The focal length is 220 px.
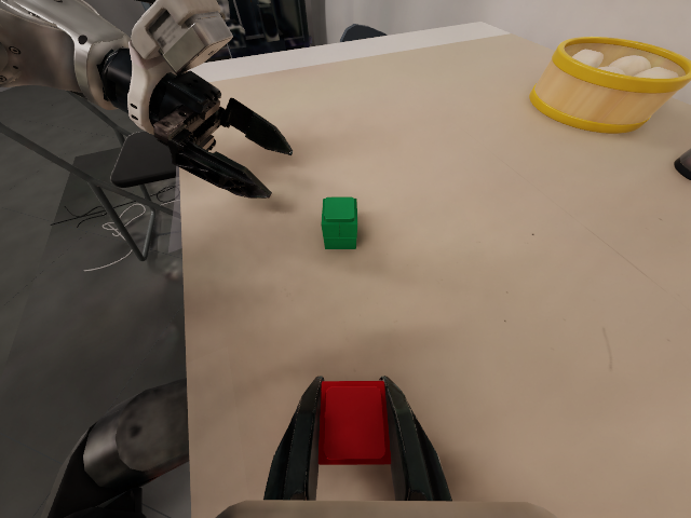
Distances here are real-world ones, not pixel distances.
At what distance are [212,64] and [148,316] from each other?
1050 mm

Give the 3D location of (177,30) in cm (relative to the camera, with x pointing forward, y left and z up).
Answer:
(14.5, 10.9, 14.9)

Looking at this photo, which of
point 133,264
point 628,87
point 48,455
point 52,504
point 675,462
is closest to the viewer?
point 675,462

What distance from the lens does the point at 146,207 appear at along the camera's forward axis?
1.357m

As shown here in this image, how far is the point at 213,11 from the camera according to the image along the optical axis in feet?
0.514

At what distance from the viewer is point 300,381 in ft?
0.539

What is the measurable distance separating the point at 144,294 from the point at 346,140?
125.9 centimetres

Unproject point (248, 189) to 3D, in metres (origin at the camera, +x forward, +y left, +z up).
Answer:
(0.207, 0.090, 0.065)

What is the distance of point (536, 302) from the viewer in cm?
19.4

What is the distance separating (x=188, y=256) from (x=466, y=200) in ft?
1.011

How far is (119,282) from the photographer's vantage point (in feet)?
3.594

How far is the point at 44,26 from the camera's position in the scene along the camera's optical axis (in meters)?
0.147

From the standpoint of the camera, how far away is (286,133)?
336 millimetres

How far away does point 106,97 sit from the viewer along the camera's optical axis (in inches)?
7.08

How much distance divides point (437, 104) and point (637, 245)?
325 millimetres

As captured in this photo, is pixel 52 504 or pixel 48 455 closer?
pixel 52 504

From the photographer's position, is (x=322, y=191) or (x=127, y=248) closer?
(x=322, y=191)
